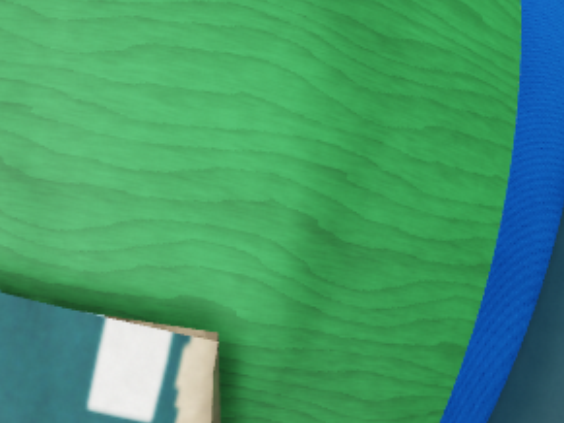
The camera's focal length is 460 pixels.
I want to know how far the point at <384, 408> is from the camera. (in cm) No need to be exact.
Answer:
~10 centimeters
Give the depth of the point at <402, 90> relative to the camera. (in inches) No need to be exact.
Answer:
~4 inches
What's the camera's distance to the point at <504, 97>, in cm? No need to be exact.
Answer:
~11 centimeters
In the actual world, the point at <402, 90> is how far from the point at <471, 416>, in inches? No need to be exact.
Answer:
~8 inches
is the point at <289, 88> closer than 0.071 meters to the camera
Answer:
no
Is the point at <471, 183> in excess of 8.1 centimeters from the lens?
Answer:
yes
